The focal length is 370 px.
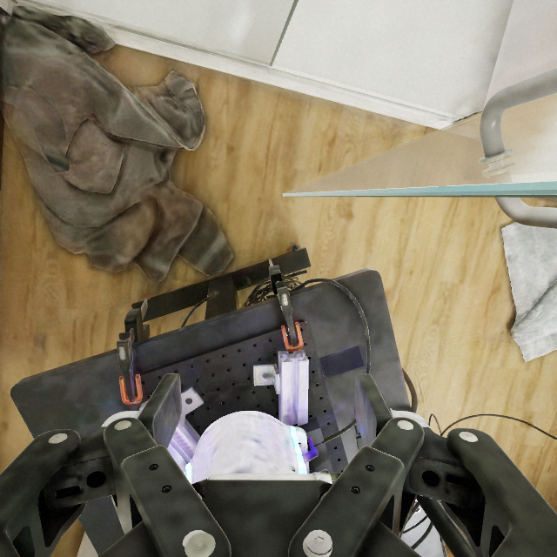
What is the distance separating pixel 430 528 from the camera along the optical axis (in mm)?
676

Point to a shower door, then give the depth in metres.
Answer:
[480, 147], 0.503 metres

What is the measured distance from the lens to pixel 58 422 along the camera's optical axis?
0.569 m

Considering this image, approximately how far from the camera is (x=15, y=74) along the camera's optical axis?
41.16 inches

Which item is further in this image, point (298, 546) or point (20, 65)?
point (20, 65)

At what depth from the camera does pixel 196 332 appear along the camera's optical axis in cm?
57.1

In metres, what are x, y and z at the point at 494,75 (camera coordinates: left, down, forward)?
(-0.757, -0.711, 1.297)

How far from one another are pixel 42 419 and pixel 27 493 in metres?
0.577

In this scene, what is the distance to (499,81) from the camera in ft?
4.192

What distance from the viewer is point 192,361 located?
0.568 m

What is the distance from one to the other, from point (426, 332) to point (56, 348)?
137.7 cm

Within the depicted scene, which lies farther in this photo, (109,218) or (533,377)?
(533,377)

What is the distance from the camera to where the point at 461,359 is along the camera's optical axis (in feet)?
5.053

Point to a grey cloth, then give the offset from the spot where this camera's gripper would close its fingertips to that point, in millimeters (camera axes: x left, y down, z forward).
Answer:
(89, 169), offset (553, -372, 913)

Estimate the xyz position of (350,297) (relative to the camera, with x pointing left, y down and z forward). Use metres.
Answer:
(-0.111, 0.029, 0.575)

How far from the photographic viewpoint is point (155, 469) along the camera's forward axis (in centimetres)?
9.7

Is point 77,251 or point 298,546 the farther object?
point 77,251

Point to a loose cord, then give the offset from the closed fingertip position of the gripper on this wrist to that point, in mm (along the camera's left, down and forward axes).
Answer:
[366, 330], offset (-142, 30, 396)

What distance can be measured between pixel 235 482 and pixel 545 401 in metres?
2.030

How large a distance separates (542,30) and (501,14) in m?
0.199
